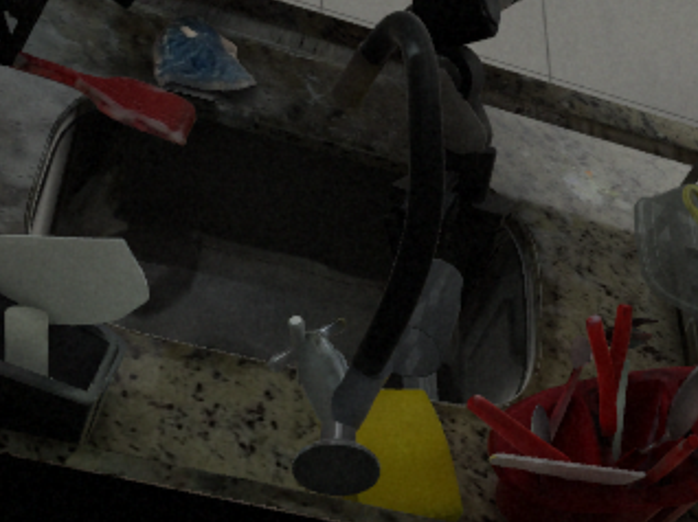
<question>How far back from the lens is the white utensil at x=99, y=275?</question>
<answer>803 mm, roughly.</answer>
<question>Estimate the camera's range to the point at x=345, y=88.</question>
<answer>Around 998 mm.</answer>
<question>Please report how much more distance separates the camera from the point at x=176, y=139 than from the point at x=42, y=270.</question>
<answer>Something like 294 mm.</answer>
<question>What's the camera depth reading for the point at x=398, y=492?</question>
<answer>The point at x=398, y=492 sits about 981 mm away.</answer>
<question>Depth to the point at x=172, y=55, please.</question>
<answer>Its depth is about 1228 mm.</answer>
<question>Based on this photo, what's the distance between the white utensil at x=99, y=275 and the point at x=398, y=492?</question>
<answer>I'd say 299 mm.</answer>
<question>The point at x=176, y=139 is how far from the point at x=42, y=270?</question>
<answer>Just about 315 mm.</answer>
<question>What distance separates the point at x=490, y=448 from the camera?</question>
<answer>It's roughly 977 mm from the lens.</answer>
